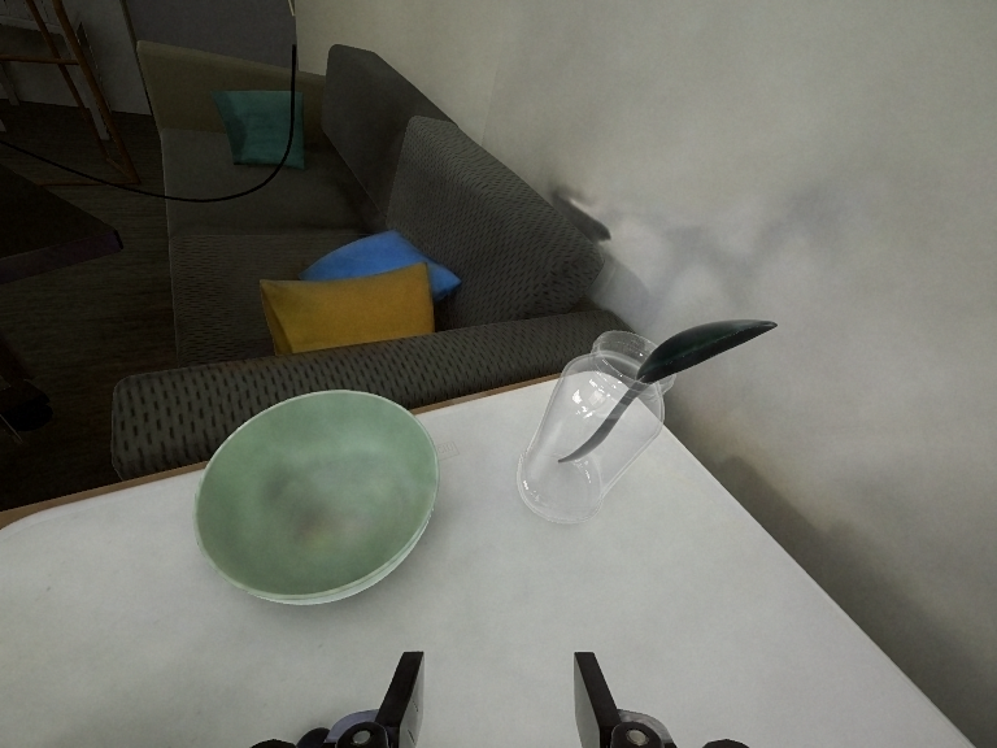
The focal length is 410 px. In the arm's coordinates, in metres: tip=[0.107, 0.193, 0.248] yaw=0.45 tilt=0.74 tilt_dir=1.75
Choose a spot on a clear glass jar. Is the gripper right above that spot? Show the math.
Clear glass jar: pixel (573, 430)
Where the gripper would land: (434, 735)
Gap right in the picture ≈ 0.065 m
Gap up in the picture ≈ 0.154 m
Picture right, in the arm's axes = (cos(yaw), sin(yaw)) = (cos(0.45), sin(0.45)) = (0.900, 0.435)
Picture up, in the arm's axes = (-sin(yaw), cos(yaw)) = (-0.435, 0.900)
Move = gap right × picture right + gap up × picture up = 0.065 × (0.900, 0.435) + 0.154 × (-0.435, 0.900) = (-0.008, 0.167) m
Goal = tip + move = (0.107, 0.193) + (-0.008, 0.167) = (0.099, 0.360) m
Distance to move = √((-0.008)² + 0.167²) = 0.167 m
Lined up (within 0.02 m)? 0.167 ≥ 0.02, so no
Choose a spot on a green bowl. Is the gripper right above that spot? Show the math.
Green bowl: pixel (329, 485)
Where the gripper would land: (434, 735)
Gap right in the picture ≈ -0.107 m
Gap up in the picture ≈ 0.152 m
Picture right, in the arm's axes = (cos(yaw), sin(yaw)) = (cos(0.45), sin(0.45)) = (0.900, 0.435)
Picture up, in the arm's axes = (-sin(yaw), cos(yaw)) = (-0.435, 0.900)
Move = gap right × picture right + gap up × picture up = -0.107 × (0.900, 0.435) + 0.152 × (-0.435, 0.900) = (-0.162, 0.090) m
Goal = tip + move = (0.107, 0.193) + (-0.162, 0.090) = (-0.055, 0.283) m
Distance to move = √((-0.162)² + 0.090²) = 0.185 m
Lined up (within 0.02 m)? 0.185 ≥ 0.02, so no
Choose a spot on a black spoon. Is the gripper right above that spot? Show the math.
Black spoon: pixel (704, 339)
Where the gripper would land: (434, 735)
Gap right in the picture ≈ 0.091 m
Gap up in the picture ≈ 0.133 m
Picture right, in the arm's axes = (cos(yaw), sin(yaw)) = (cos(0.45), sin(0.45)) = (0.900, 0.435)
Picture up, in the arm's axes = (-sin(yaw), cos(yaw)) = (-0.435, 0.900)
Move = gap right × picture right + gap up × picture up = 0.091 × (0.900, 0.435) + 0.133 × (-0.435, 0.900) = (0.024, 0.159) m
Goal = tip + move = (0.107, 0.193) + (0.024, 0.159) = (0.131, 0.352) m
Distance to move = √(0.024² + 0.159²) = 0.161 m
Lined up (within 0.02 m)? 0.161 ≥ 0.02, so no
